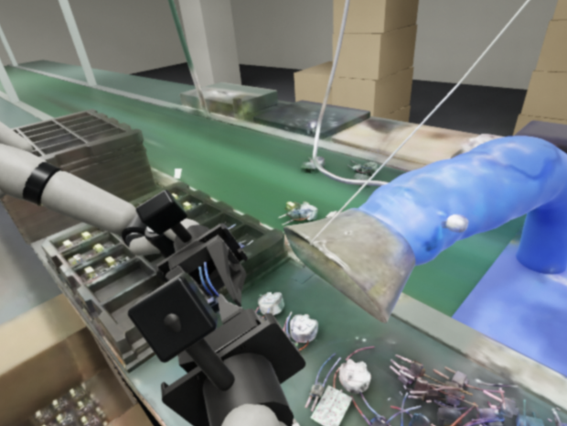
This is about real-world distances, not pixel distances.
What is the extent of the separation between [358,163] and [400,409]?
2.439 ft

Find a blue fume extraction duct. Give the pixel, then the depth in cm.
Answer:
(405,239), 34.5 cm

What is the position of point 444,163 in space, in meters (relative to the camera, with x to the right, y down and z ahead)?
(0.185, -0.056, 0.413)

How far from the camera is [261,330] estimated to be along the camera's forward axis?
0.868 ft

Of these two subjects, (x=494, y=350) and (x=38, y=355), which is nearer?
(x=494, y=350)

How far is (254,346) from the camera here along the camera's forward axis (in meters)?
0.269

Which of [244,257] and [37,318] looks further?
[37,318]

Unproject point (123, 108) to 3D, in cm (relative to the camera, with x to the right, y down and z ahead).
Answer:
(-84.0, -54.4, 188.7)

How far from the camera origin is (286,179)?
100.6cm

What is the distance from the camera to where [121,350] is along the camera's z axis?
19.61 inches

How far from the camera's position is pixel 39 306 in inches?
49.96

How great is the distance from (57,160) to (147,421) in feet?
2.236

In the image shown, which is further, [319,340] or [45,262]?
[45,262]

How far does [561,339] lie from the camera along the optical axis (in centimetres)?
49.1

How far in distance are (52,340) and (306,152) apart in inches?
40.93

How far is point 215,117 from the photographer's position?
1.567 metres

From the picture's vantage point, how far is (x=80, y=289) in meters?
0.593

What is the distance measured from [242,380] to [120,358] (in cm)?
35.5
